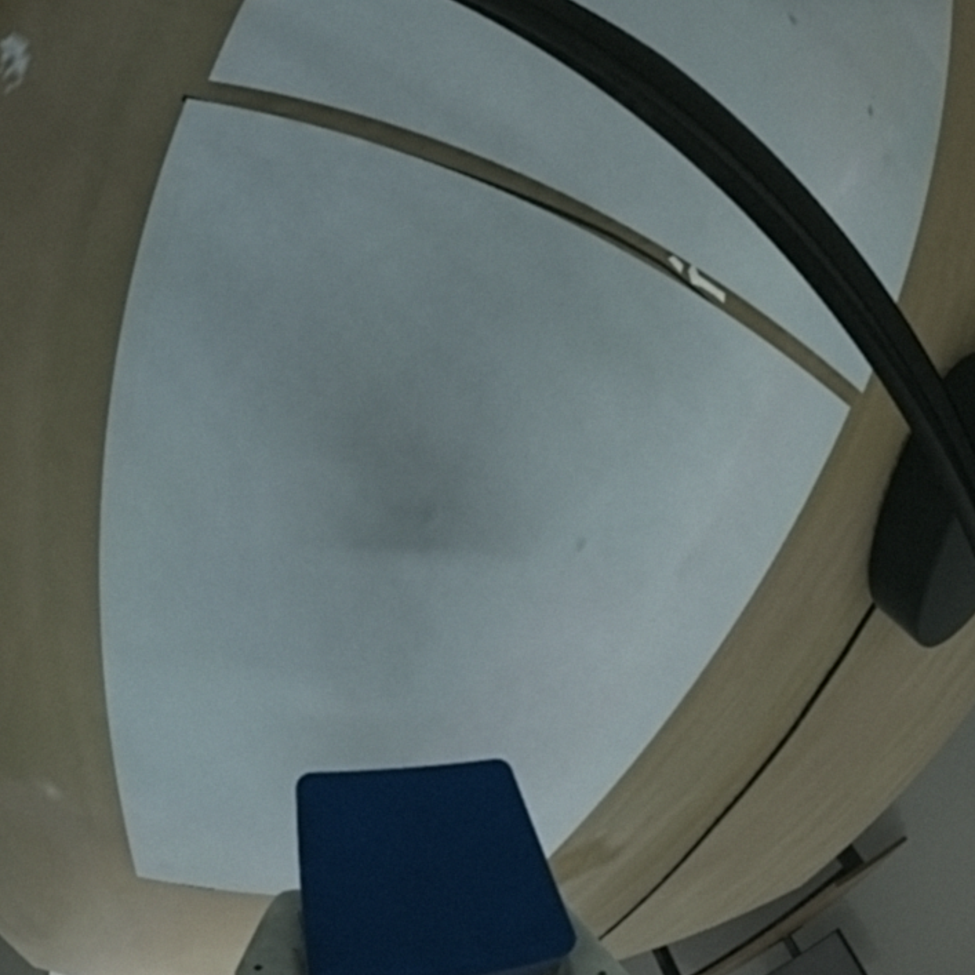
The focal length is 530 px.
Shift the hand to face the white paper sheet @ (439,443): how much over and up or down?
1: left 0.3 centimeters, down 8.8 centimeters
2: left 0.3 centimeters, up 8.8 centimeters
2: left 0.3 centimeters, up 8.8 centimeters
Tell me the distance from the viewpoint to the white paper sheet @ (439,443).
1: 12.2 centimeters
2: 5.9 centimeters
1: 12.2 centimeters
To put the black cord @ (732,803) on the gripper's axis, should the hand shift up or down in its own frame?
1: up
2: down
2: down
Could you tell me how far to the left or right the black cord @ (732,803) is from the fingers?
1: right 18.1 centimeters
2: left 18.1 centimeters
1: right 18.1 centimeters
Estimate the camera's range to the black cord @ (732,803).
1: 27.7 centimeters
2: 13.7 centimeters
1: 27.7 centimeters
